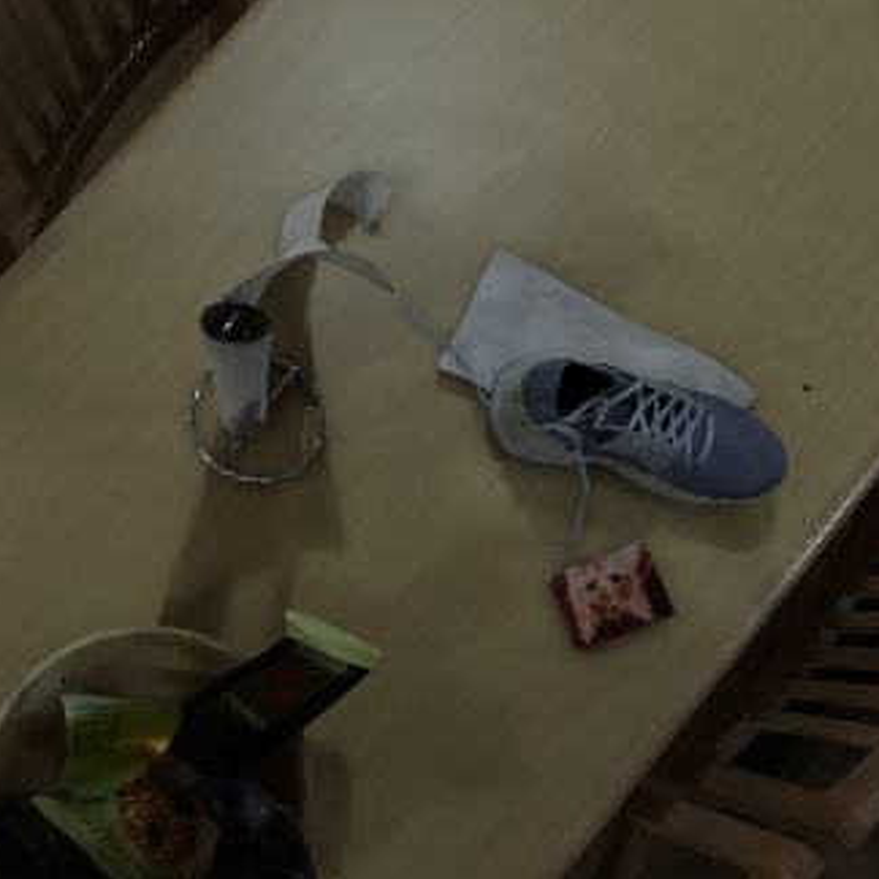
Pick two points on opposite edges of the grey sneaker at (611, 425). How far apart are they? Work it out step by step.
Physical size ≈ 27.0 cm
Opposite edges: (491, 393), (786, 472)
Size in pixels = sqrt((786 - 491)^2 + (472 - 393)^2) = 305 px
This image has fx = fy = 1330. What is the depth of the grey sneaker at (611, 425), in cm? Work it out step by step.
Depth = focal length * physical size / size in pixels = 1330 * 27.0 / 305 = 117.7 cm
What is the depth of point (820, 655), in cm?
141.8
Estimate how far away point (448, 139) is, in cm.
127.3
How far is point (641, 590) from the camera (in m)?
1.224
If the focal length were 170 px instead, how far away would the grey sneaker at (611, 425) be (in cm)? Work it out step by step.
Depth = focal length * physical size / size in pixels = 170 * 27.0 / 305 = 15.0 cm
